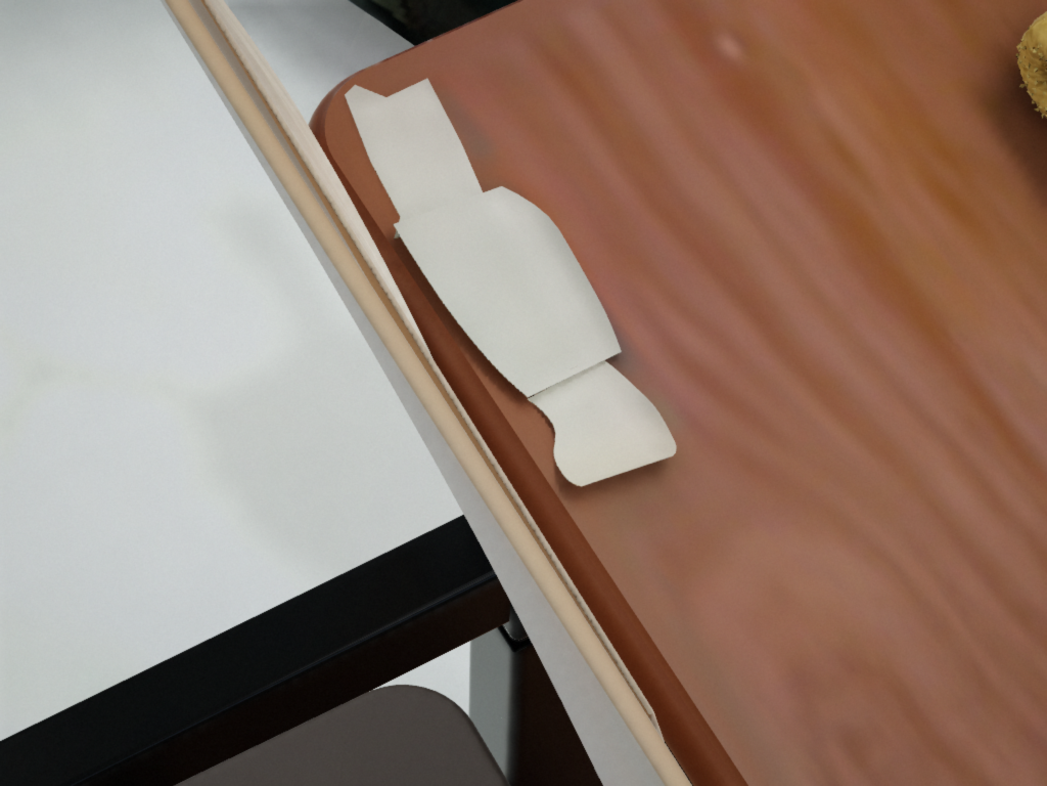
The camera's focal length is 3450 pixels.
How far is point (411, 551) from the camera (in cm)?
87.5
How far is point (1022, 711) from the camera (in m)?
0.692
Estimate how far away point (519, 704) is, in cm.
93.8
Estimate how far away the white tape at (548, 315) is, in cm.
78.6
